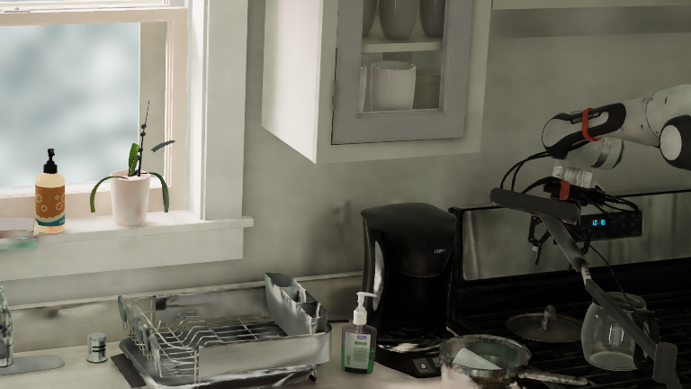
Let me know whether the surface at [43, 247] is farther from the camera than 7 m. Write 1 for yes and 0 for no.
0

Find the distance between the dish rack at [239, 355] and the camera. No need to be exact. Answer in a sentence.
It's about 3.2 m away.

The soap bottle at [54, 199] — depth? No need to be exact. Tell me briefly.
3.4 m from the camera.

